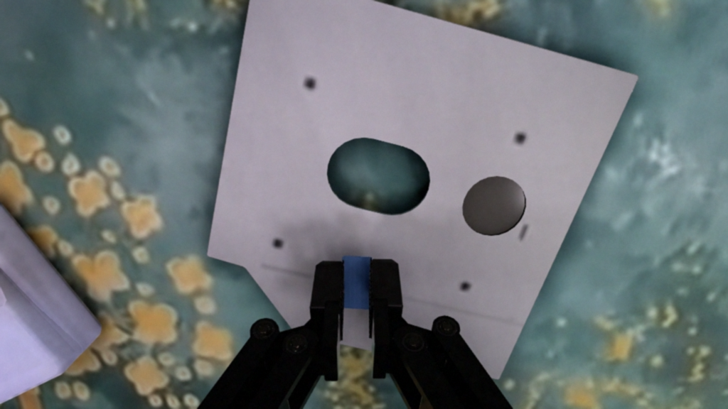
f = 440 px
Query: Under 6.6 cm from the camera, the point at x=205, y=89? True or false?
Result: false
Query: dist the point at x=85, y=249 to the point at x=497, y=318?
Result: 16.8 cm
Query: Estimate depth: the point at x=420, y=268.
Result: 16.5 cm
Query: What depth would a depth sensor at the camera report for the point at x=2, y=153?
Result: 16.4 cm
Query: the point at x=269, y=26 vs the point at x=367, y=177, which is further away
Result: the point at x=367, y=177
